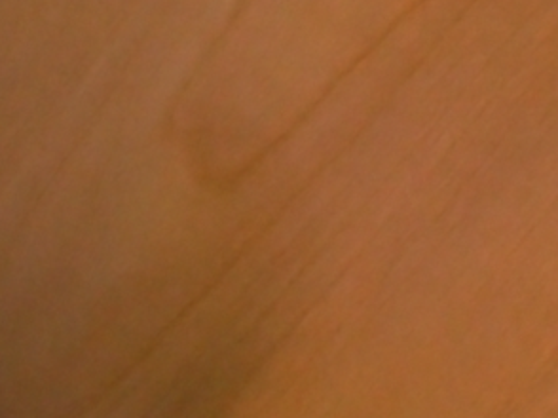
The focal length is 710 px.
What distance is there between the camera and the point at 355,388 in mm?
171

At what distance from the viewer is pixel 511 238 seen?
168 mm

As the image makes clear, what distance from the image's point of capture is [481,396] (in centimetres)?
16.8

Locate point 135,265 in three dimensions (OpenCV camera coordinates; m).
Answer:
(-0.033, 0.014, 0.177)

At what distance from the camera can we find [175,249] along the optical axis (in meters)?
0.18

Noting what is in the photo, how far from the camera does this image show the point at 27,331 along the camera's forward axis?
18.0 cm

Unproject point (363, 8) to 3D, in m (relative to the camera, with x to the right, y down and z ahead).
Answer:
(0.021, -0.047, 0.172)

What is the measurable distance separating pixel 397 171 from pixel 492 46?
0.04m

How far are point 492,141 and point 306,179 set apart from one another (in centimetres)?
4.6

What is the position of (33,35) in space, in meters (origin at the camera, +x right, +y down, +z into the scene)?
(-0.055, -0.039, 0.180)

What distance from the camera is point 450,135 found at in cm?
17.0

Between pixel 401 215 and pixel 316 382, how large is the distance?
1.82 inches

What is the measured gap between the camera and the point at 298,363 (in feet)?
0.57

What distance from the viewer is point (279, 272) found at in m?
0.17

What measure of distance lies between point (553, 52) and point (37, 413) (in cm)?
15.3

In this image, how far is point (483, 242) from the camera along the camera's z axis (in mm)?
169
